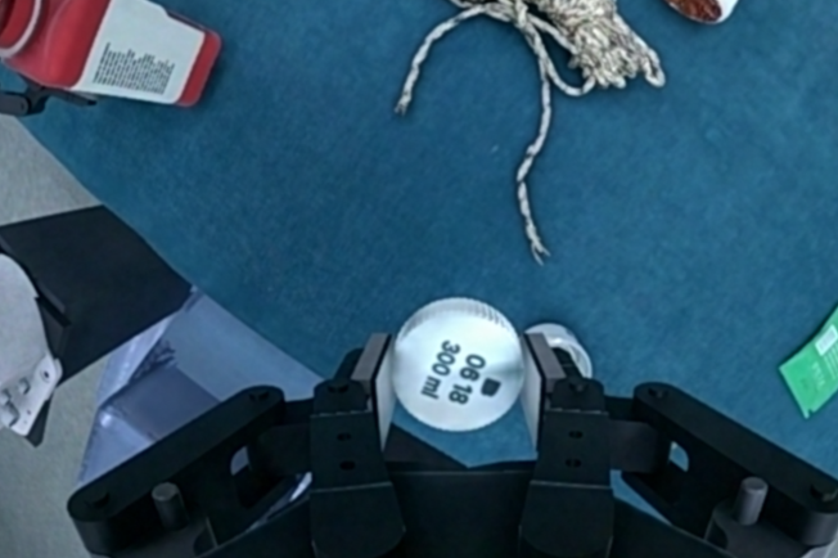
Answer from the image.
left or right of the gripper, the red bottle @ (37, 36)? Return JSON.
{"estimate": "left"}

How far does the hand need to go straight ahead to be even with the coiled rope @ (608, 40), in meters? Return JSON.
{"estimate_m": 0.174}

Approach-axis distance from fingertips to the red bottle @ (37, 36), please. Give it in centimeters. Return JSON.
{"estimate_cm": 2.7}

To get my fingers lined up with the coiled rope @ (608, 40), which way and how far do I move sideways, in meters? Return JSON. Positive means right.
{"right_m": 0.101}

